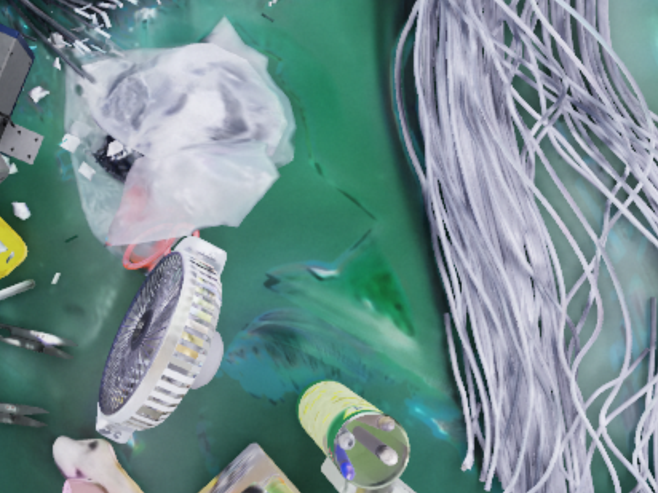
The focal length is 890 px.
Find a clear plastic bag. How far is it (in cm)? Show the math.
Position in the image: (208, 117)
Opposite edges: (71, 165), (295, 125)
Size in the image = √((295 − 71)² + (165 − 125)²) = 228 px
Real size ≈ 24.3 cm
Distance = focal length × real size ÷ size in the image = 890 × 24.3 ÷ 228 = 94.9 cm
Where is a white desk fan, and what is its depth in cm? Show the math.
Position in the image: (158, 354)
Opposite edges: (120, 443), (218, 247)
Size in the image = √((218 − 120)² + (443 − 247)²) = 219 px
Real size ≈ 19.8 cm
Distance = focal length × real size ÷ size in the image = 890 × 19.8 ÷ 219 = 80.5 cm
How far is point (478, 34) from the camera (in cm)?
94.1
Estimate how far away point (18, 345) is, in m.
0.937
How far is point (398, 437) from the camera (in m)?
0.784
